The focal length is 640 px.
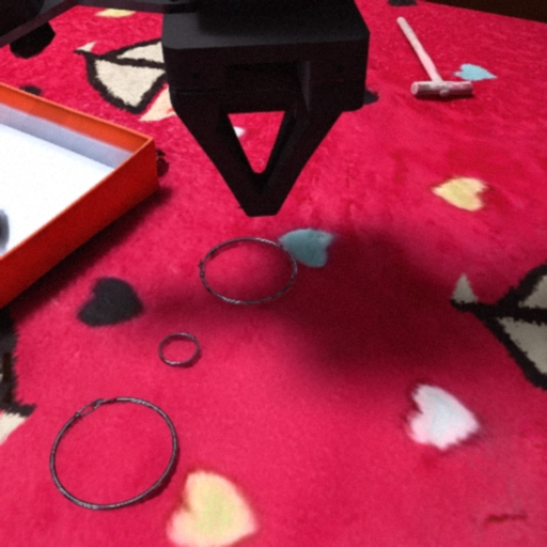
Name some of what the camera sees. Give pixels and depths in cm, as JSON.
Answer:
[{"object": "thin dark hoop", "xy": [172, 458], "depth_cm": 25.1}, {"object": "small dark ring", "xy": [178, 363], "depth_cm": 28.4}, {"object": "small wooden mallet", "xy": [448, 87], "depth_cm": 45.9}]

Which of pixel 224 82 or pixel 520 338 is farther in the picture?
pixel 520 338

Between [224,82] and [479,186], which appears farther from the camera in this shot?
[479,186]

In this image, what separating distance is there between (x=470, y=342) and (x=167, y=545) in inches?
6.40

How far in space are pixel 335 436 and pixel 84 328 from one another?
0.419ft

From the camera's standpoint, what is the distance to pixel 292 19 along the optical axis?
0.208 m

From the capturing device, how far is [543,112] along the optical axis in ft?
1.485

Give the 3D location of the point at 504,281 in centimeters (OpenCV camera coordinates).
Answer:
(11.9, 0.4, 33.0)

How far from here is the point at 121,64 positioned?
19.63 inches

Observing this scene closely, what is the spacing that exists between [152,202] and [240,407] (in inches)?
5.92

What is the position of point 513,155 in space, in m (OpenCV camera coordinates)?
(0.154, -0.076, 0.412)

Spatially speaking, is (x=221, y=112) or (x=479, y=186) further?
(x=479, y=186)

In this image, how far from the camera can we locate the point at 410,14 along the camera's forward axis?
0.575 metres

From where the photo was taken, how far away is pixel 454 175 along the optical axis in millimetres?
395

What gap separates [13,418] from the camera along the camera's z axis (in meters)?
0.265

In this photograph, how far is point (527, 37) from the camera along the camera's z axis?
1.781 ft

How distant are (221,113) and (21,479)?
0.159 meters

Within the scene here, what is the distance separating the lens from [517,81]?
19.08 inches
